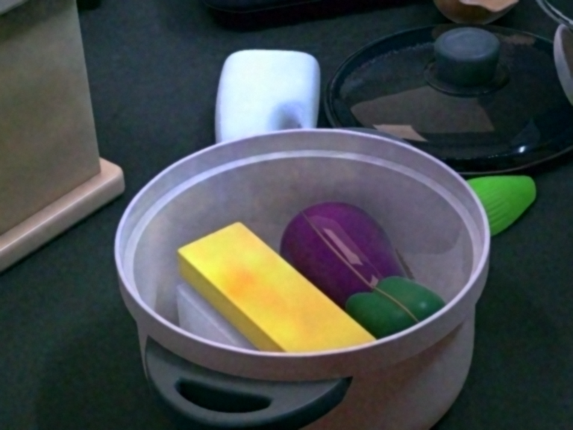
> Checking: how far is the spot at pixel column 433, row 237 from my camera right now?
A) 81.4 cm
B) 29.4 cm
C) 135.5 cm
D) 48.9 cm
D)
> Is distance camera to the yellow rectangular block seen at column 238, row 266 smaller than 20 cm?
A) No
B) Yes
A)
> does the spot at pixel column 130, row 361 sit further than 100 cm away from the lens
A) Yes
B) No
B)
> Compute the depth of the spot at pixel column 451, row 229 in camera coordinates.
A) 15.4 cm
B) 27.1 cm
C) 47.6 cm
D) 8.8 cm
C)
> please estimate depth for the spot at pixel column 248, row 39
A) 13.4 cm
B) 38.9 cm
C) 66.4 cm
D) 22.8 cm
C)
